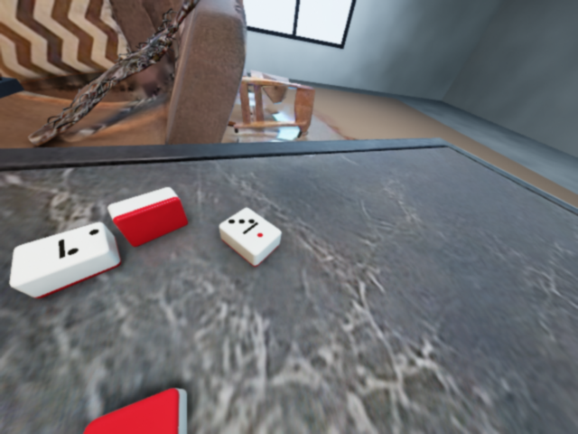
Judging by depth only, is the white domino tile at column 41, row 264 nearer to the viewer than pixel column 94, row 40? (yes/no)
Answer:
Yes
What depth does the camera see the frayed strip at column 80, row 109 at?
Answer:
Approximately 44.4cm
For this image, determine the depth of pixel column 116, row 221.
Answer:
Approximately 8.4cm
Give the depth of pixel column 144, row 306 relative to the camera.
Answer:
Approximately 8.1cm
Pixel column 315, row 421: more than 13cm from the lens or not? (yes/no)
Answer:
No
